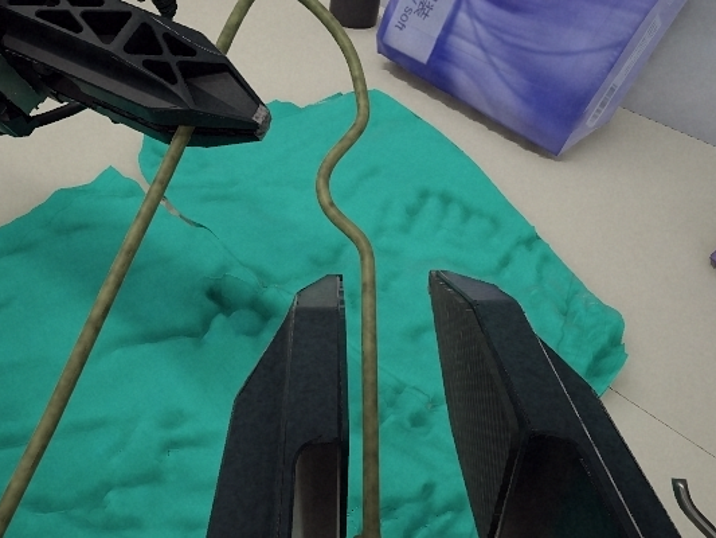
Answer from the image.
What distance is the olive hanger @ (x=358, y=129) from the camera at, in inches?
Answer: The depth is 5.6in.
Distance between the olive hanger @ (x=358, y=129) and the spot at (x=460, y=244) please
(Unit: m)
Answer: approx 0.223m
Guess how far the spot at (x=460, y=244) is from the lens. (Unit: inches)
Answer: About 13.8in.
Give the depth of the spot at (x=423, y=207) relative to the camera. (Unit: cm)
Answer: About 37.5cm from the camera.
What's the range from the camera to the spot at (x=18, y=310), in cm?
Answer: Approximately 26.7cm.
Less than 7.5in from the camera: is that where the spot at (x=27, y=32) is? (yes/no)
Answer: Yes
